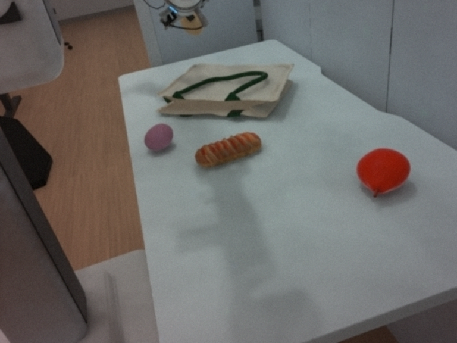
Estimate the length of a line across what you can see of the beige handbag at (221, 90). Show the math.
Real span ~ 34.3 cm
Endpoints: (160, 90), (287, 90)
Span in the image = 287 - 160 = 127 px
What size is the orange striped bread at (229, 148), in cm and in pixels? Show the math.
Real span ~ 14.6 cm
Endpoints: (195, 160), (260, 138)
Span in the image = sqrt((260 - 195)**2 + (160 - 138)**2) = 69 px
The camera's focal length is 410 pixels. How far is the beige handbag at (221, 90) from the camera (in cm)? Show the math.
Depth = focal length * real span / span in the image = 410 * 34.3 / 127 = 110.7 cm
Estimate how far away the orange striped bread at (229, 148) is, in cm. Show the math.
Depth = focal length * real span / span in the image = 410 * 14.6 / 69 = 86.8 cm
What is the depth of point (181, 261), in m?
0.632
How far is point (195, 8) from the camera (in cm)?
59.7
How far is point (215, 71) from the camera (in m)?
1.177
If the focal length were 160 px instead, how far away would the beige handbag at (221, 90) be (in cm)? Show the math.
Depth = focal length * real span / span in the image = 160 * 34.3 / 127 = 43.2 cm
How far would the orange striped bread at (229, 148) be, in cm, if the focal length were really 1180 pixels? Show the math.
Depth = focal length * real span / span in the image = 1180 * 14.6 / 69 = 249.7 cm
